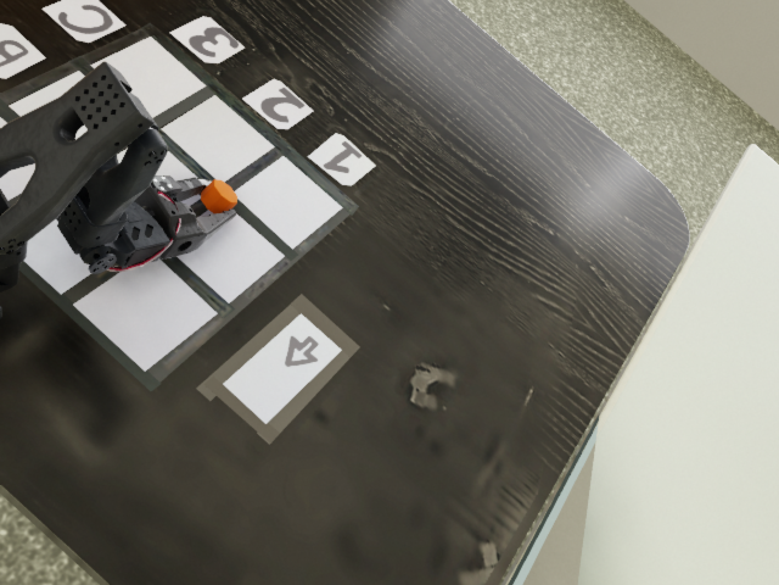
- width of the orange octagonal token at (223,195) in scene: 3 centimetres
